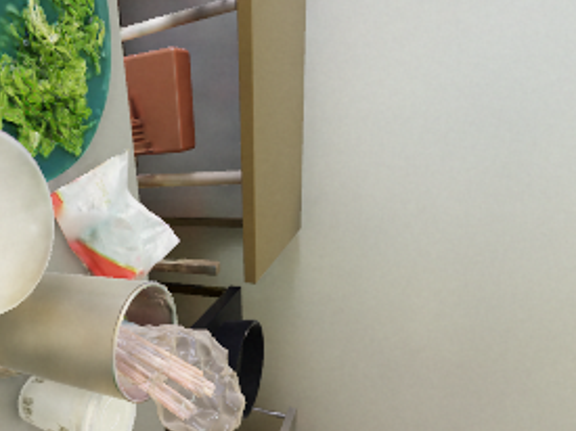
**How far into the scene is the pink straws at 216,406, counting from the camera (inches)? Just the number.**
11.5

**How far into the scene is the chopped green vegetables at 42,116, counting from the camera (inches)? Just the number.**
14.8

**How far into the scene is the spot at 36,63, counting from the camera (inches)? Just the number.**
14.8

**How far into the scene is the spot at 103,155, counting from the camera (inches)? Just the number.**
20.0

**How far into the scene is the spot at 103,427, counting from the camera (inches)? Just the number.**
13.4

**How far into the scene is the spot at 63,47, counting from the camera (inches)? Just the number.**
15.6

